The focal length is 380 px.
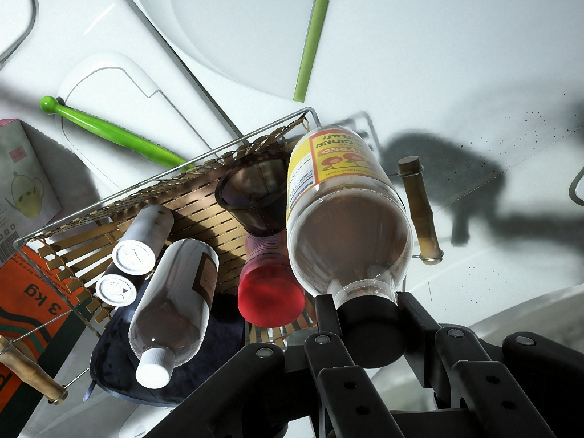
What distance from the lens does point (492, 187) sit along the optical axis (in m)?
0.47

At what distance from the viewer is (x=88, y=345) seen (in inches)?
23.29

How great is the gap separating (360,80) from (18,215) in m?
0.40

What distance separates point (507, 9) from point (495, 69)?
58 millimetres

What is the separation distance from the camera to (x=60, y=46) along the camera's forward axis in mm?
393

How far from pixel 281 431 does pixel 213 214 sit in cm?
37.2

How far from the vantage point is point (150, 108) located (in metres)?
0.42

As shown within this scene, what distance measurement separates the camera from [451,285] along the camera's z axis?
471 mm

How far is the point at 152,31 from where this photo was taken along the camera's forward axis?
399 mm

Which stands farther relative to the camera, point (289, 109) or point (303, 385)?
point (289, 109)

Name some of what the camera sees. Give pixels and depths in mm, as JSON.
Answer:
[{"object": "clear bottle", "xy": [370, 225], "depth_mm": 170}, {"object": "white rounded panel", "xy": [95, 81], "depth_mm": 403}]

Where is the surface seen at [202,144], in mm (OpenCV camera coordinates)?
(-103, -87, 442)

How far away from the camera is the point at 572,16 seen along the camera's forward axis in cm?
39.4

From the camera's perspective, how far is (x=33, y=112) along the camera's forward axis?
422mm

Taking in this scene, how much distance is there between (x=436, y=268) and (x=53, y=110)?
46.6 centimetres

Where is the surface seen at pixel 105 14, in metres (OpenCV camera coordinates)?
(-0.185, -0.203, 0.380)

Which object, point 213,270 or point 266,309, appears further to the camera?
point 213,270
